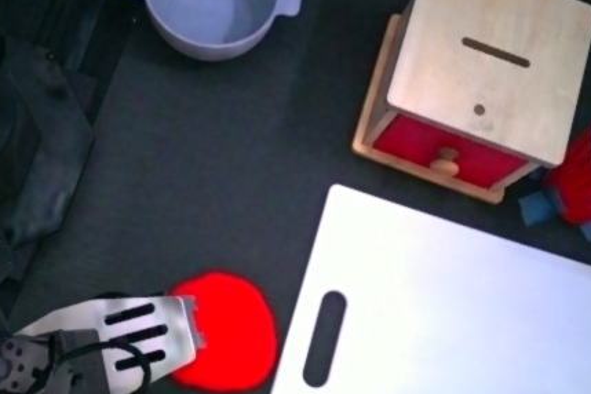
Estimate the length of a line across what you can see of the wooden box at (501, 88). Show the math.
Actual size ≈ 18.7 cm
Edges: (378, 51), (574, 110)
Apparent size = sqrt((574 - 378)^2 + (110 - 51)^2) = 205 px
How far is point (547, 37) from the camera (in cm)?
54.4
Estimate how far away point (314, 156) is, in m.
0.614
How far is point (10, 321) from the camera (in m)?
0.551
